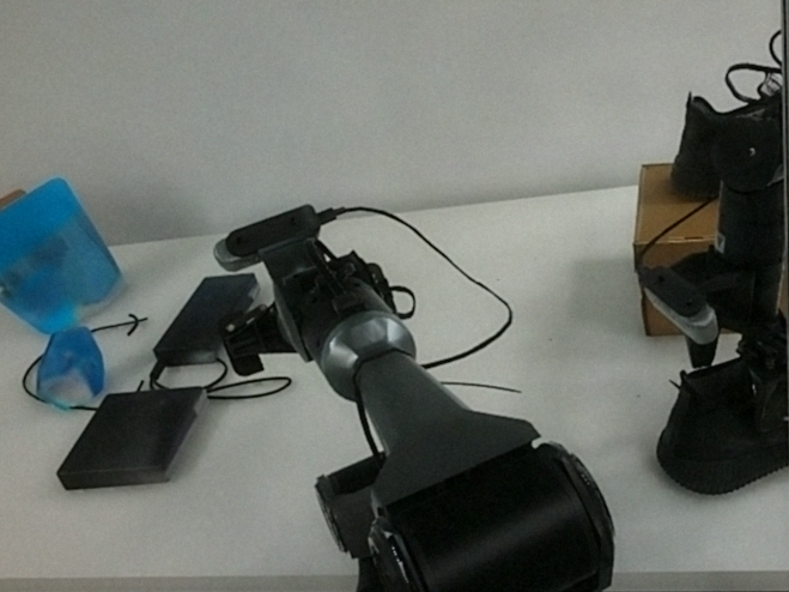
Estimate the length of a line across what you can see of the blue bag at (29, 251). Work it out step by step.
Actual size ≈ 20.0 cm
Endpoints: (3, 208), (73, 324)
Size in the image = √((73 − 3)² + (324 − 208)²) = 135 px
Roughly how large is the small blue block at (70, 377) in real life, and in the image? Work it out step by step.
Actual size ≈ 10.4 cm
Endpoints: (70, 328), (70, 406)
Size in the image = 406 − 328 = 78 px
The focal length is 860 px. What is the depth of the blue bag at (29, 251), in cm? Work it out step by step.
Distance from the camera = focal length × actual size ÷ size in the image = 860 × 20.0 ÷ 135 = 127.4 cm
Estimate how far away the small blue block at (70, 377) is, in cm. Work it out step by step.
Distance from the camera = focal length × actual size ÷ size in the image = 860 × 10.4 ÷ 78 = 114.7 cm
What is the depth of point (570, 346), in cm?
102.0
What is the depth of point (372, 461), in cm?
64.3
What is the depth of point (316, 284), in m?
0.544
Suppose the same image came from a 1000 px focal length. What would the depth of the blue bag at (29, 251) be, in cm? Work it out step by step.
Distance from the camera = focal length × actual size ÷ size in the image = 1000 × 20.0 ÷ 135 = 148.1 cm
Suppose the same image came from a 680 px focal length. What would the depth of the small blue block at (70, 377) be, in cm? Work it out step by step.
Distance from the camera = focal length × actual size ÷ size in the image = 680 × 10.4 ÷ 78 = 90.7 cm
